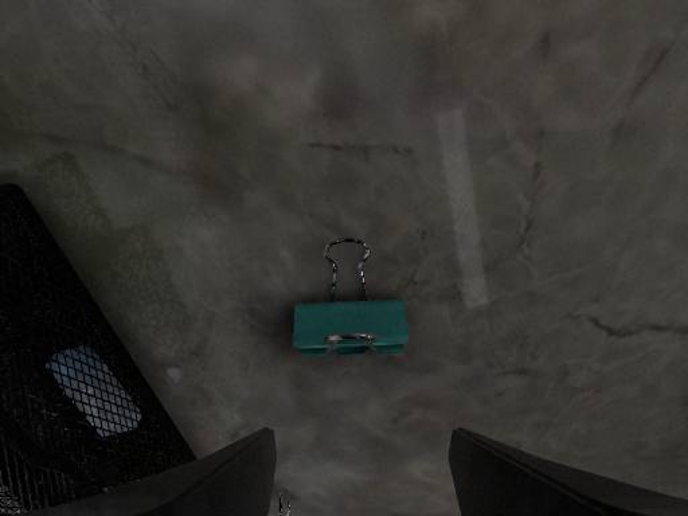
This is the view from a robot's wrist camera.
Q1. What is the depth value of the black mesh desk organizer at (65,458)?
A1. 167mm

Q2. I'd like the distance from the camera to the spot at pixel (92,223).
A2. 187mm

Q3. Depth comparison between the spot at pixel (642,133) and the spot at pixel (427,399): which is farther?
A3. The spot at pixel (427,399)

